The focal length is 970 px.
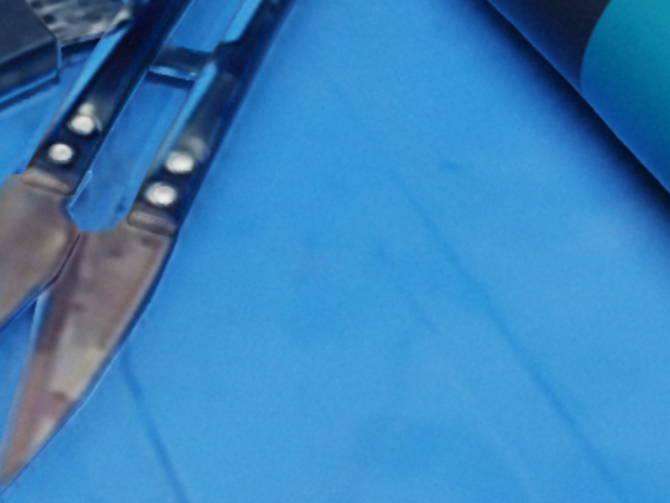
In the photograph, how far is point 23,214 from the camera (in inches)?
5.11

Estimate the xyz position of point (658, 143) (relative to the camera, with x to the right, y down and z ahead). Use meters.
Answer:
(0.047, -0.016, 0.147)

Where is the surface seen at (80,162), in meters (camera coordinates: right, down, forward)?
(-0.036, -0.013, 0.136)

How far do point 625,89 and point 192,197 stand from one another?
0.067 meters

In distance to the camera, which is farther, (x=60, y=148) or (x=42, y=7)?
(x=42, y=7)

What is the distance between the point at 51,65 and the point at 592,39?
3.31 inches

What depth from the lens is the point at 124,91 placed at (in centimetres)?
14.7

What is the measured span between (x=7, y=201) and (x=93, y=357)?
2.7cm

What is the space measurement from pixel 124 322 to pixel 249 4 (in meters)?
0.065

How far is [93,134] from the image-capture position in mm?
139

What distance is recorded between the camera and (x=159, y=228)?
0.134m

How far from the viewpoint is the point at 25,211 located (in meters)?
0.130

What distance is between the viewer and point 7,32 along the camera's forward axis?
0.149 meters

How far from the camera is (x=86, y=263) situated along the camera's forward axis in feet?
0.422

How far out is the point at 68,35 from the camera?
6.16 inches
